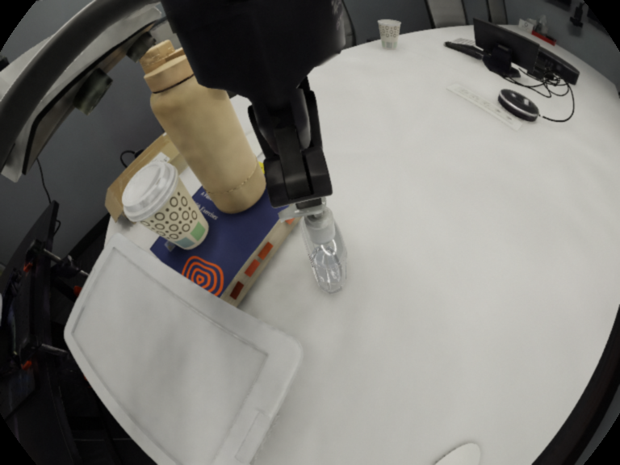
In this picture, how far from the camera is the spot at x=448, y=454? Use centimetres. -> 18.4 cm.
What depth does the camera see the tan water bottle at x=213, y=120 at? Use centimetres. -> 24.1 cm.
Estimate the distance from the camera to the paper cup at x=179, y=228. Use centimetres. -> 30.1 cm.
Could you estimate how far the clear pump bottle at x=330, y=266 is from the camera? Use centimetres. -> 24.3 cm.
